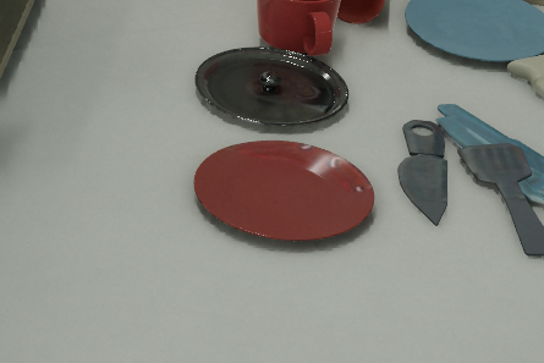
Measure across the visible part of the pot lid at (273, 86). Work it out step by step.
Actual size ≈ 9.8 cm
Edges: (194, 77), (348, 96)
Size in pixels = sqrt((348 - 194)^2 + (96 - 77)^2) = 155 px
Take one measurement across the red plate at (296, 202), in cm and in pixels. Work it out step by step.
Actual size ≈ 10.5 cm
Edges: (194, 190), (373, 190)
Size in pixels = 373 - 194 = 179 px
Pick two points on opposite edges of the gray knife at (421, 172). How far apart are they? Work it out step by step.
Actual size ≈ 3.1 cm
Edges: (397, 172), (447, 172)
Size in pixels = 447 - 397 = 50 px
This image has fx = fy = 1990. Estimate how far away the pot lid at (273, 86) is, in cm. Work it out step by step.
Distance = focal length * actual size / size in pixels = 1990 * 9.8 / 155 = 125.8 cm
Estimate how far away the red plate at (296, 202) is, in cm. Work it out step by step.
Distance = focal length * actual size / size in pixels = 1990 * 10.5 / 179 = 116.7 cm
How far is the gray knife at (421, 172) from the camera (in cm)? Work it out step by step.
Distance = focal length * actual size / size in pixels = 1990 * 3.1 / 50 = 123.4 cm
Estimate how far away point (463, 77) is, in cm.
131.1
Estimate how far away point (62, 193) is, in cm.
113.2
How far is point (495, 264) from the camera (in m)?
1.133
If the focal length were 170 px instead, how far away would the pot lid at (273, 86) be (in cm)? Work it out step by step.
Distance = focal length * actual size / size in pixels = 170 * 9.8 / 155 = 10.7 cm
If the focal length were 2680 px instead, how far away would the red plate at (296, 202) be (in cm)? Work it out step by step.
Distance = focal length * actual size / size in pixels = 2680 * 10.5 / 179 = 157.2 cm
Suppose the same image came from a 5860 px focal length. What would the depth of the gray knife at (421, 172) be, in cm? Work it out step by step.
Distance = focal length * actual size / size in pixels = 5860 * 3.1 / 50 = 363.3 cm
